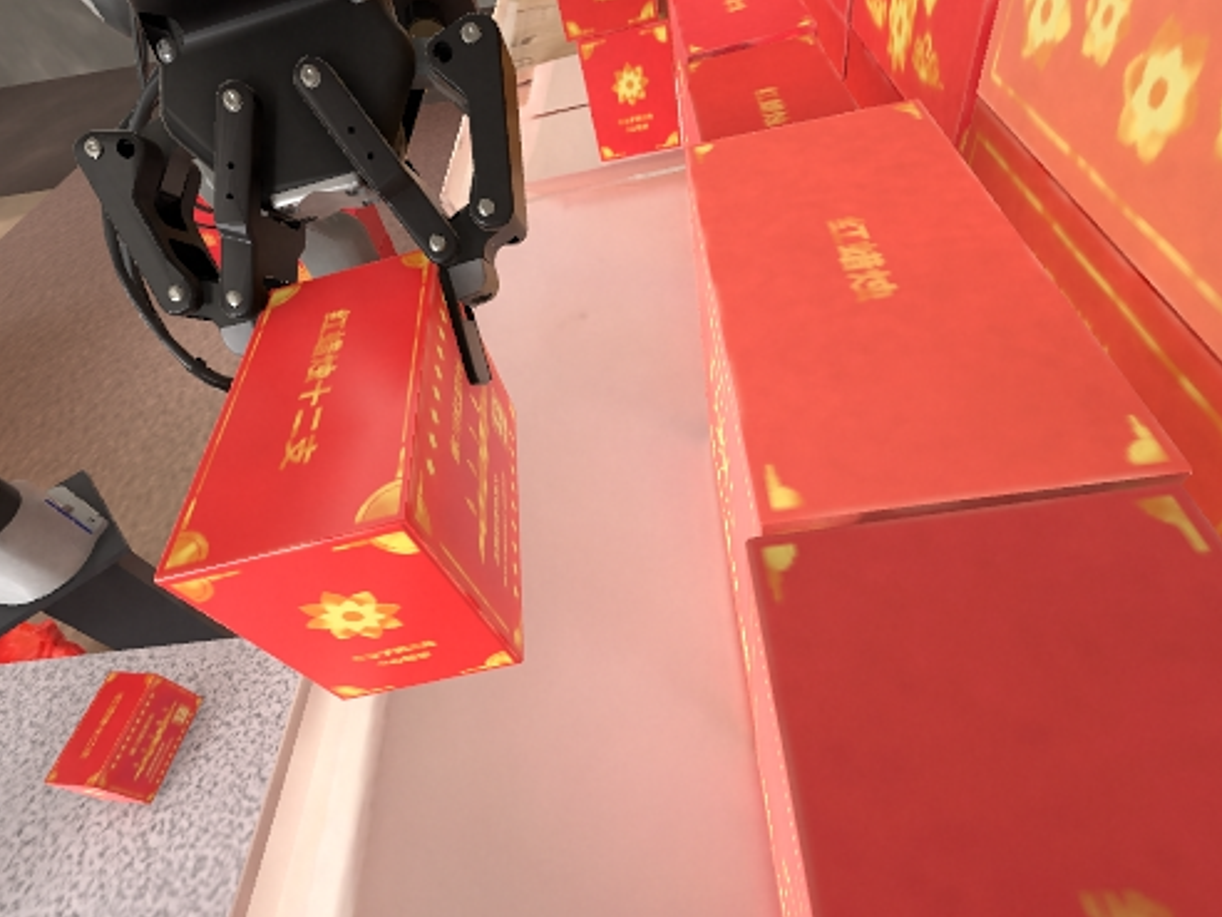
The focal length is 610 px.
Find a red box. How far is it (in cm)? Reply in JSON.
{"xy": [378, 441], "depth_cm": 15.3}
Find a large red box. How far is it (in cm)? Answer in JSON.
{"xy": [932, 296], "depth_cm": 12.5}
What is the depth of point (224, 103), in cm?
18.4
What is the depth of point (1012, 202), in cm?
15.7
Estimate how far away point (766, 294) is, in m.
0.135
